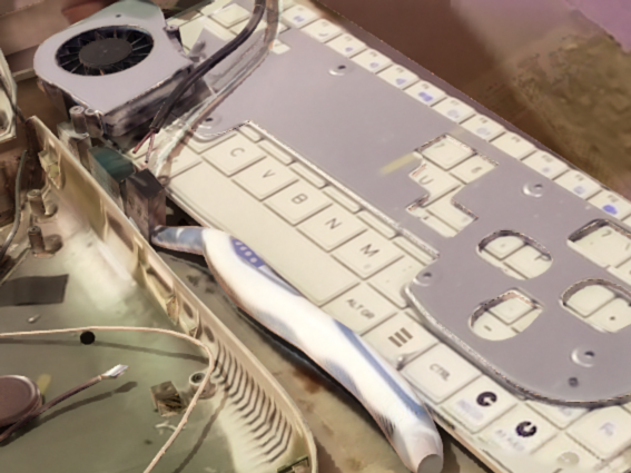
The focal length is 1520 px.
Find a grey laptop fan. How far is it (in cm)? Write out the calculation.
Position in the image: (126, 68)
Endpoints: (52, 103), (181, 35)
Apparent span = sqrt((181 - 52)^2 + (103 - 35)^2) = 146 px
True span: about 4.8 cm
Distance from the camera = focal length * true span / apparent span = 1520 * 4.8 / 146 = 50.0 cm
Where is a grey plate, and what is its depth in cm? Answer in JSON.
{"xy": [546, 355], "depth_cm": 38.8}
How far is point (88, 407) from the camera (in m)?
0.398
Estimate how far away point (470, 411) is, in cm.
37.9
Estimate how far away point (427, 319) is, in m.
0.406
